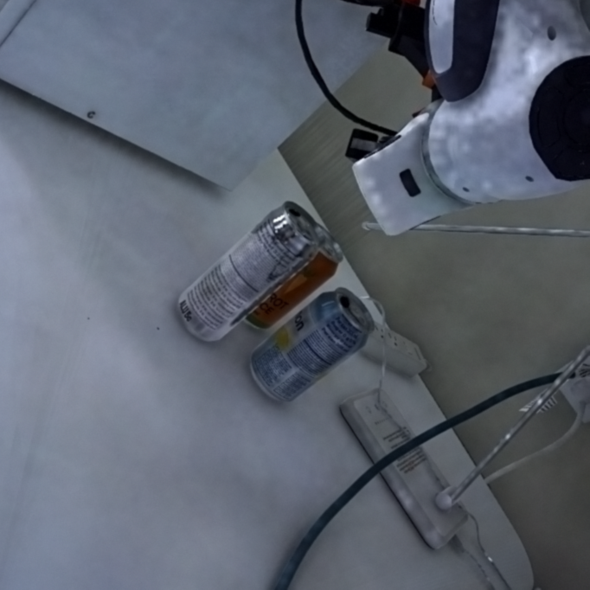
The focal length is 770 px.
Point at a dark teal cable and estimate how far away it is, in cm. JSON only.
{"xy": [421, 439], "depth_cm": 78.6}
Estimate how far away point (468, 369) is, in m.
1.067
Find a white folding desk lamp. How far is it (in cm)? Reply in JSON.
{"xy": [418, 487], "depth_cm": 83.7}
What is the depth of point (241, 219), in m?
1.005
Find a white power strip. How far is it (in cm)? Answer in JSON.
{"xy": [407, 363], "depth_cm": 103.9}
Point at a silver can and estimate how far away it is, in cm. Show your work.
Location: (219, 305)
Edges: (187, 330), (311, 217)
Span in pixels = √((311 − 187)² + (330 − 217)²) = 168 px
True span ≈ 15.9 cm
Distance from the camera = focal length × true span ÷ span in pixels = 770 × 15.9 ÷ 168 = 72.9 cm
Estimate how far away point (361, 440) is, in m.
0.842
